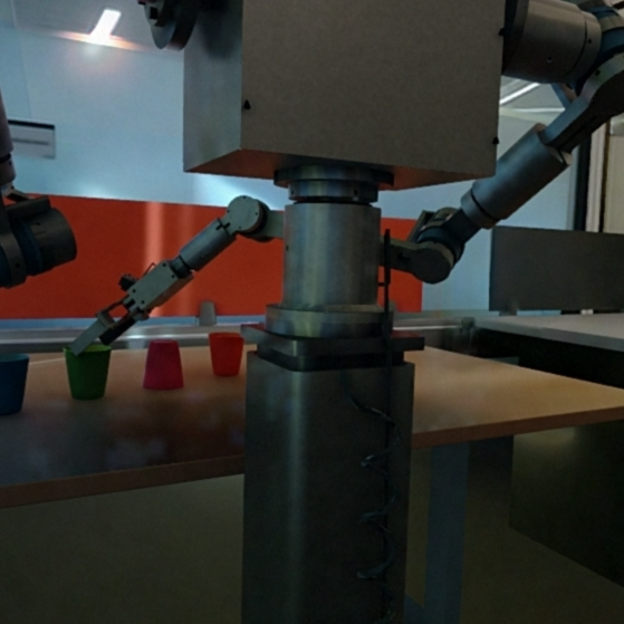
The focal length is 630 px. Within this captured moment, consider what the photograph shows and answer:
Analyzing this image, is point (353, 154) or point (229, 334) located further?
point (229, 334)

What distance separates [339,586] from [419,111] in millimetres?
461

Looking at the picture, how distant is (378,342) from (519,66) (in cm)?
37.4

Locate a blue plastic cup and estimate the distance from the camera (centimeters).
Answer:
(8, 370), 92.9 centimeters

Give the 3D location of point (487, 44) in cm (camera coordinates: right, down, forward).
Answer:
(17.0, -25.9, 60.8)

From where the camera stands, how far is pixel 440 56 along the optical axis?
58.5 cm

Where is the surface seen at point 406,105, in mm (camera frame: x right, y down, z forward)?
(87, -189, 574)

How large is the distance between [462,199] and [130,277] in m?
0.550

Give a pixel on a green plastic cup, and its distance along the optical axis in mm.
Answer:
(87, 365), 1041 mm

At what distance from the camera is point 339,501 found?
606 millimetres

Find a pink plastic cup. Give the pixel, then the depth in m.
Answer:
[160, 375], 1.147 m

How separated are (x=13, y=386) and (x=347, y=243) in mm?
609

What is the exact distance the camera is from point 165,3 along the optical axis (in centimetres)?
53.3

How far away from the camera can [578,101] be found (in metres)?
0.787

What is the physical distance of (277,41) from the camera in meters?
0.514

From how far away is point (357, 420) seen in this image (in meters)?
0.606

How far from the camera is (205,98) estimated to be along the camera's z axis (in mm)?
590

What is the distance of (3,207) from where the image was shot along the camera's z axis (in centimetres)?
65.0

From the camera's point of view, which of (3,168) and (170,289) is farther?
(170,289)

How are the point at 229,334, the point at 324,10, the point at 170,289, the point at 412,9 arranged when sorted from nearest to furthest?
1. the point at 324,10
2. the point at 412,9
3. the point at 170,289
4. the point at 229,334

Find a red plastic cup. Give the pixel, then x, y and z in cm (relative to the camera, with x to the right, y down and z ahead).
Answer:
(227, 348), at (-17.2, 7.4, 127.6)
